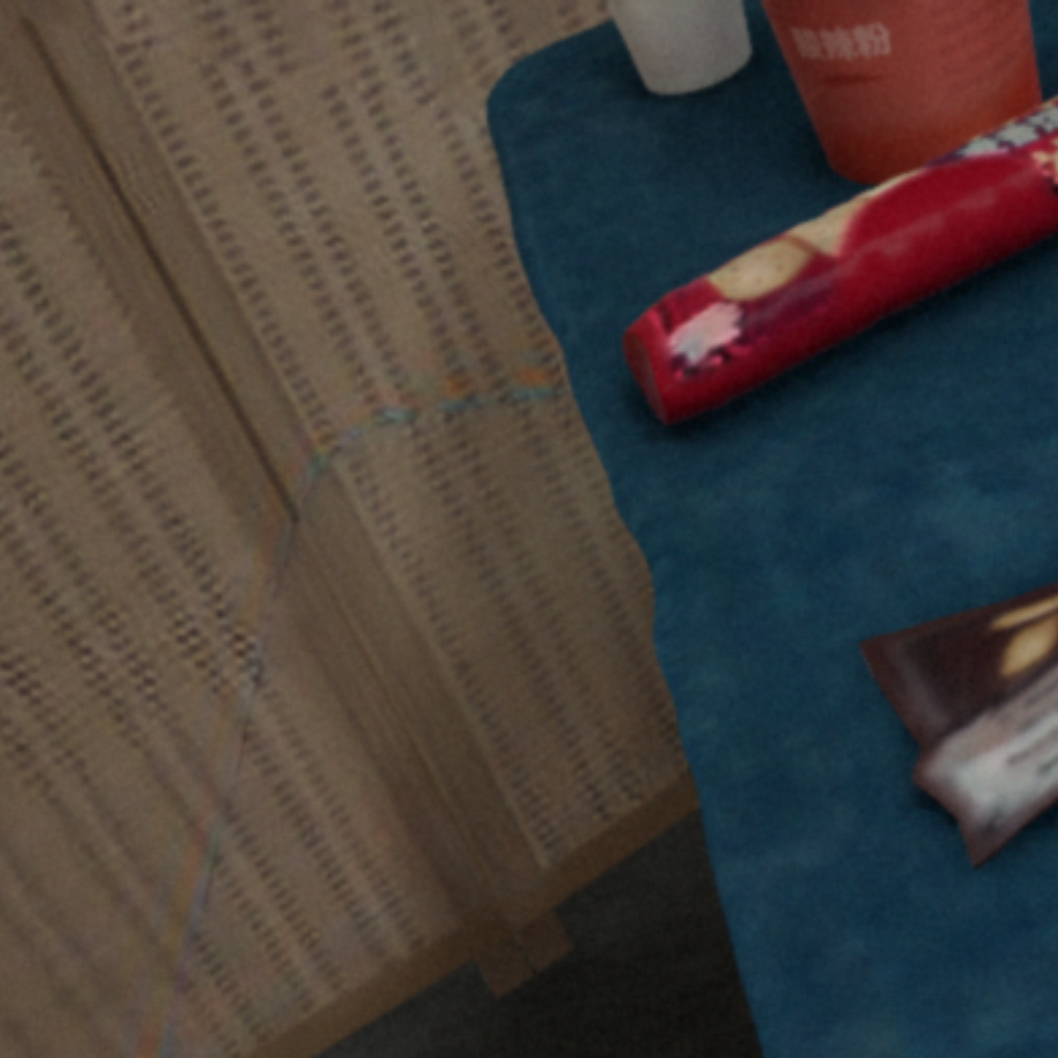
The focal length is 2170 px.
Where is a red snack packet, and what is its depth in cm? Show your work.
Location: (907, 217)
Opposite edges: (872, 189), (928, 297)
Size in pixels = √((928 − 872)² + (297 − 189)²) = 122 px
True size ≈ 4.3 cm
Distance from the camera = focal length × true size / size in pixels = 2170 × 4.3 / 122 = 76.5 cm
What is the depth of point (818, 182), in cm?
86.6
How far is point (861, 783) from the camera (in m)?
0.59
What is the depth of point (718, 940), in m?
1.65
